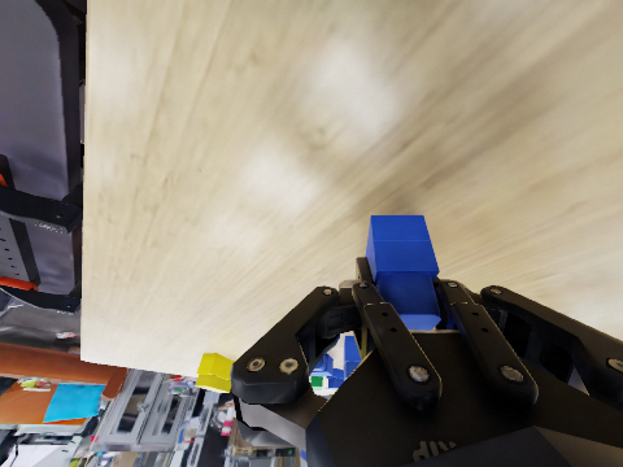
**Question:** Between the yellow block located at column 214, row 376 and the blue building block located at column 379, row 226, what's the distance?
**Answer:** Estimated: 54.1 cm.

**Question:** In this picture, how far from the camera is the blue building block located at column 379, row 226?
**Answer:** About 13.4 cm.

**Question:** closer one? the yellow block located at column 214, row 376 / the surface at column 502, row 113
**Answer:** Should be the surface at column 502, row 113.

**Question:** what is distance of the surface at column 609, row 263 to the camera
**Answer:** Approximately 19.3 cm.

**Question:** quick check: the surface at column 499, row 183 or the surface at column 332, row 385 closer to cam?
**Answer:** Going with the surface at column 499, row 183.

**Question:** Judging by depth only, is the surface at column 110, row 131 nearer to the viewer than the surface at column 273, row 71? Return a boolean.
**Answer:** false

**Question:** From this vantage point, how far off is the surface at column 223, row 218?
**Answer:** 20.1 cm or so.

**Question:** I want to know how far the surface at column 332, row 385 is from the surface at column 502, row 113.
**Answer:** The distance is about 61.3 cm.

